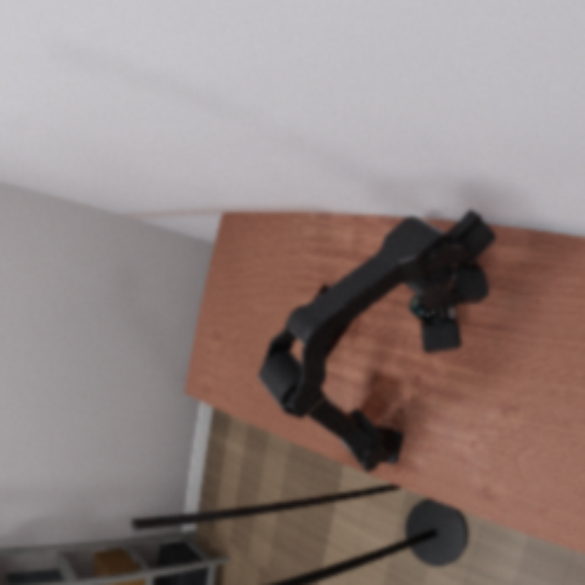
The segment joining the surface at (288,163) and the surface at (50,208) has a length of 155.0 cm.
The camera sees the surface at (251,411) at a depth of 119.0 cm.
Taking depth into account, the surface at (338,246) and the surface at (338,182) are 23.5 cm apart.
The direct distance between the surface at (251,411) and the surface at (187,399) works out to 139.8 cm.
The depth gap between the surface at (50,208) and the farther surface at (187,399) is 55.1 cm.
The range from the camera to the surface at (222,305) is 138.6 cm.
